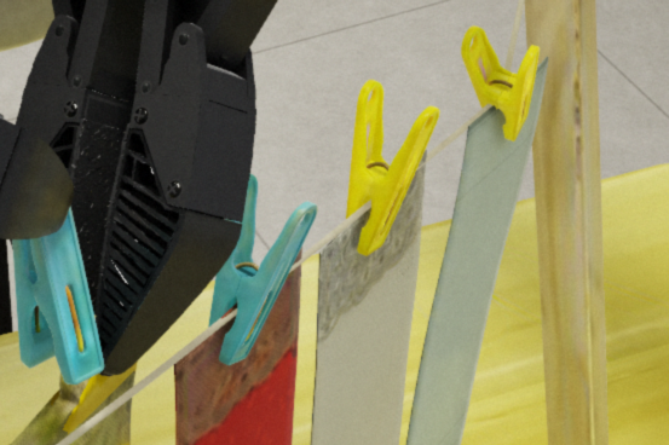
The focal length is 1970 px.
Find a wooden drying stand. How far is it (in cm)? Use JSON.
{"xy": [571, 172], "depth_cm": 78.5}
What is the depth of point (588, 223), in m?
0.80
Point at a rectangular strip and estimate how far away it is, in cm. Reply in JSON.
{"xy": [365, 391], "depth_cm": 72.6}
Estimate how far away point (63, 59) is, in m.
0.56
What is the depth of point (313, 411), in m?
0.69
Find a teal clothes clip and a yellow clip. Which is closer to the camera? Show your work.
Teal clothes clip: at (47, 271), depth ~ 51.5 cm
Yellow clip: at (515, 93), depth ~ 69.9 cm
Compare the depths: 51.5 < 69.9
Closer to the camera: teal clothes clip
